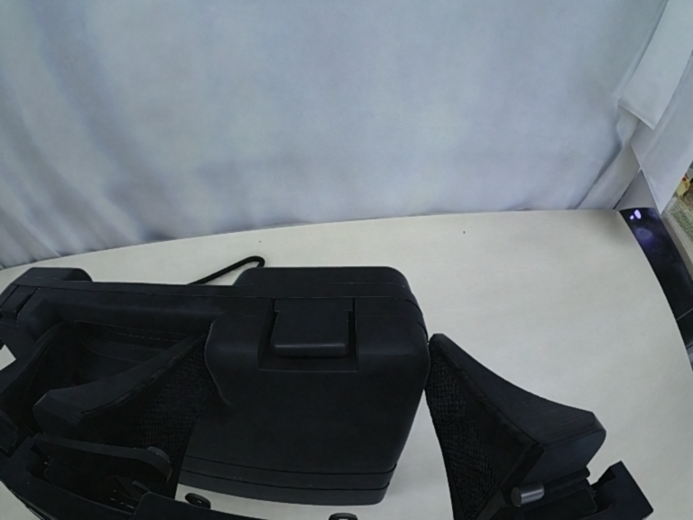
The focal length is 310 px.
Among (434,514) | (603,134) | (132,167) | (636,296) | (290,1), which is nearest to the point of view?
(290,1)

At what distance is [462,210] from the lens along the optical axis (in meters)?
0.433

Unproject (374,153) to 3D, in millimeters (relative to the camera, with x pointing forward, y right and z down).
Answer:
(331, 31, -121)

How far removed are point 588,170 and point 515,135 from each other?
0.629 ft

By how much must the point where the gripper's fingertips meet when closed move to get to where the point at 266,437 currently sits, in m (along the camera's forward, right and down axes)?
(0.009, -0.025, 0.043)

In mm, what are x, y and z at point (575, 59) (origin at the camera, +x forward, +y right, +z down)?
(223, 260, -228)

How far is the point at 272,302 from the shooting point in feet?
0.378

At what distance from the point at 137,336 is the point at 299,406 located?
0.112 m

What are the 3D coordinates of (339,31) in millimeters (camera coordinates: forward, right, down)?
(211, -6, -196)

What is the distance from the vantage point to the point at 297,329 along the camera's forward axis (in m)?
0.100

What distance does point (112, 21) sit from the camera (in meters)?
0.149

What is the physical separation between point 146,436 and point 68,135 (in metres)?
0.364

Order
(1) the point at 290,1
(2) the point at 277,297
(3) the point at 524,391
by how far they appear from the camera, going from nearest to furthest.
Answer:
1. (3) the point at 524,391
2. (2) the point at 277,297
3. (1) the point at 290,1

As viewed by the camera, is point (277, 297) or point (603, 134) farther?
point (603, 134)

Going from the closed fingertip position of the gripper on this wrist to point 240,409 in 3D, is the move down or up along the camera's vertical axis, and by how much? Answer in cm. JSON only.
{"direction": "down", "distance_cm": 2.2}

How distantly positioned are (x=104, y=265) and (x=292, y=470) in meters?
0.424

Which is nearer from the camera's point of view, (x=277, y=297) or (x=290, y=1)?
(x=277, y=297)

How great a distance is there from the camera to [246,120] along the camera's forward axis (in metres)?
0.277

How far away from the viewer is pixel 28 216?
286mm

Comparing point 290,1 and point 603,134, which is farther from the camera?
point 603,134

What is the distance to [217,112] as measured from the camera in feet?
0.857

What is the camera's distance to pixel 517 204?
43.9 cm

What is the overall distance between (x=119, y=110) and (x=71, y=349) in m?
0.246

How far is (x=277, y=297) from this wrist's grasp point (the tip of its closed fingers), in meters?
0.028

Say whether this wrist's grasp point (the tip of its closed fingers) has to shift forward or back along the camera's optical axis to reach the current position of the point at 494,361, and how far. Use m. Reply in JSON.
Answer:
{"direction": "forward", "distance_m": 0.198}

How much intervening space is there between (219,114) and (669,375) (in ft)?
2.427

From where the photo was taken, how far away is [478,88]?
0.879 feet
